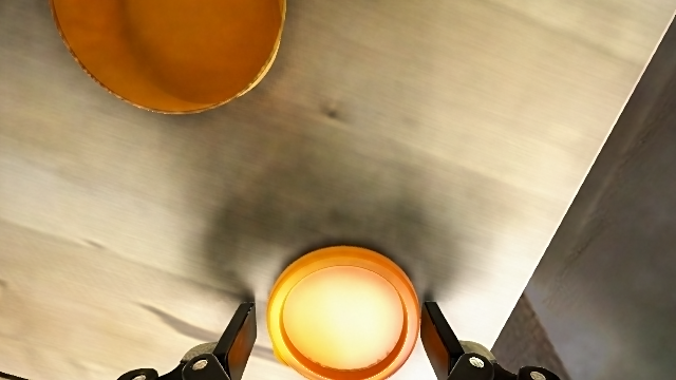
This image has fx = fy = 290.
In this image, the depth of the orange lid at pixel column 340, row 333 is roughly 6.0 in.
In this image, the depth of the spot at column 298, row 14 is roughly 4.8 in.
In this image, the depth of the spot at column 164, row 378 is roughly 4.2 in.
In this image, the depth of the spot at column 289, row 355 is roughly 6.0 in.
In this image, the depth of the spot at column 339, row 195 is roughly 5.5 in.
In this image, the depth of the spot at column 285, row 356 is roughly 6.0 in.
